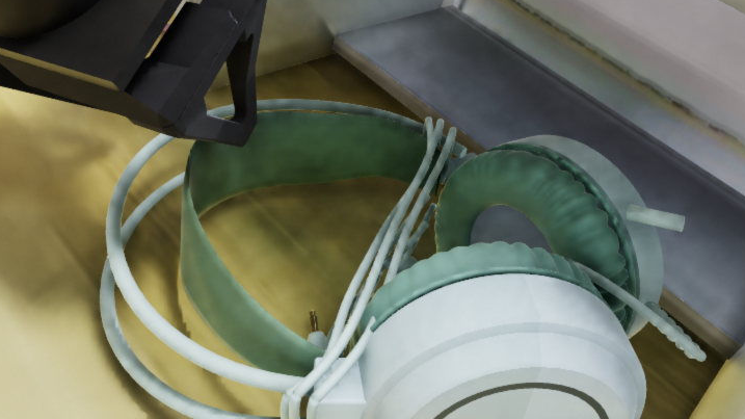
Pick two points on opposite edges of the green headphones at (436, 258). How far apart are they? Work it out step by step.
Real span ≈ 21.2 cm
Endpoints: (105, 258), (662, 258)
Span in the image = 662 - 105 = 557 px
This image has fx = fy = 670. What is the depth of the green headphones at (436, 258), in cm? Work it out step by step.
Depth = focal length × real span / span in the image = 670 × 21.2 / 557 = 25.5 cm
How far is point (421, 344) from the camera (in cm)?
19.9
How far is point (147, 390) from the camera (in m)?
0.240
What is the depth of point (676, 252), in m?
0.366
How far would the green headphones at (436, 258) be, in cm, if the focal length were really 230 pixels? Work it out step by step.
Depth = focal length × real span / span in the image = 230 × 21.2 / 557 = 8.8 cm
